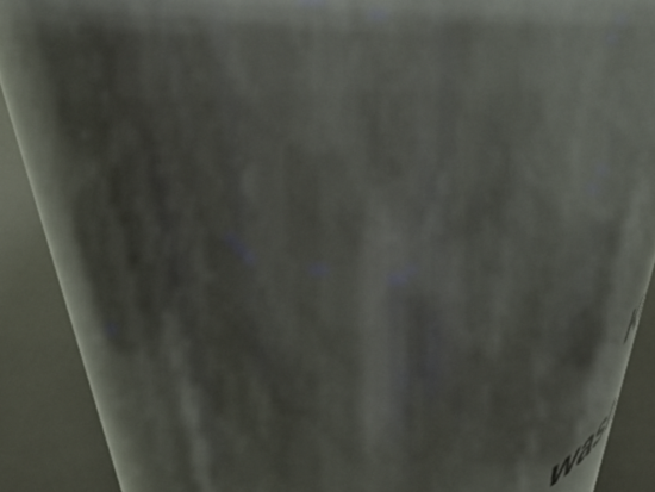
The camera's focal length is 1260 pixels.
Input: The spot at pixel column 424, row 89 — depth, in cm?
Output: 10.1 cm
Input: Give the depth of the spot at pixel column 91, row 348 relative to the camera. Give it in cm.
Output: 14.0 cm
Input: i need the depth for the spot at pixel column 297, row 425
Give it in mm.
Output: 126 mm
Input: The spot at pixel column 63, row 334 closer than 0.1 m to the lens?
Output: No
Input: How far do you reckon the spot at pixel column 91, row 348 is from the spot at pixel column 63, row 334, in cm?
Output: 9.7 cm
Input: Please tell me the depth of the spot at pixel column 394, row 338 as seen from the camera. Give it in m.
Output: 0.118 m
